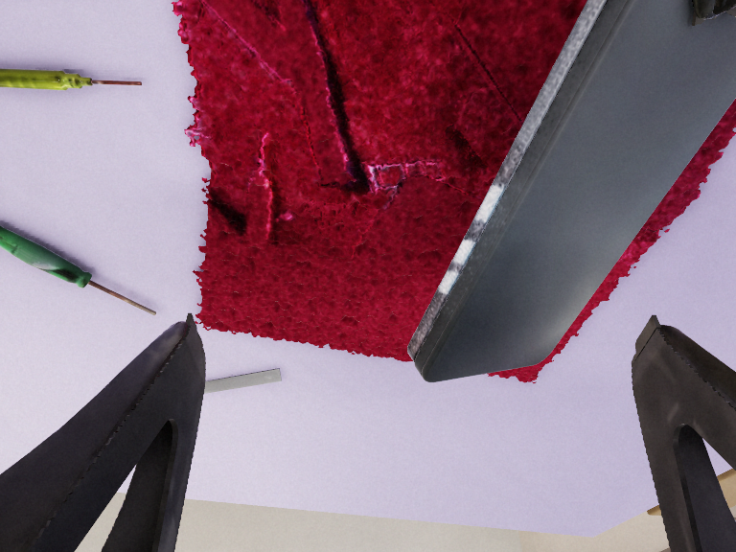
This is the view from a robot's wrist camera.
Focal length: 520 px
how far in front of the tool tip is the grey metal blade, along the approach
Answer in cm. Answer in a sentence.
Looking down the gripper's axis, the fingertips are behind the grey metal blade by 16.4 centimeters.

Tell me the sideways distance I'd have to cover to line up with the dark grey rounded slab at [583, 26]. Answer in cm. Answer in a sentence.
Laterally, the dark grey rounded slab lies away from the gripper tips by 4.4 centimeters to the right.

In gripper-forward terms, how far away is the small yellow-green screwdriver at [18, 80] from the tips? Answer in cm. Answer in a sentence.
Measured along the approach axis, the fingertips are short of the small yellow-green screwdriver at [18, 80] by 16.1 centimeters.

does the gripper need to shift right to line up with the spot at [733, 141]
(Y/N)
Y

